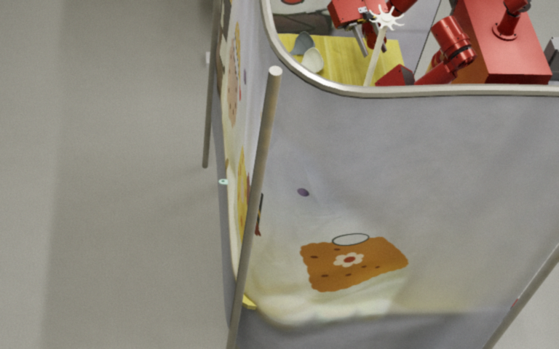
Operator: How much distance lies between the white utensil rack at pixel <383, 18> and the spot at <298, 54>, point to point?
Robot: 0.51 m.
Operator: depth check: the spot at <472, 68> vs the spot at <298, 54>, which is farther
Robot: The spot at <298, 54>.
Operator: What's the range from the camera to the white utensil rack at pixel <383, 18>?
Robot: 2.20 m.
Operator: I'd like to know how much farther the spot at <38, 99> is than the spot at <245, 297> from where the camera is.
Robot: 1.28 m.
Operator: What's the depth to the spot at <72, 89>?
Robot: 3.44 m.
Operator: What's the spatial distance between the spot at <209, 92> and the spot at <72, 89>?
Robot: 0.83 m.
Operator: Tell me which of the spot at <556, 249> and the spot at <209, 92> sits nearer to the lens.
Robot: The spot at <556, 249>.
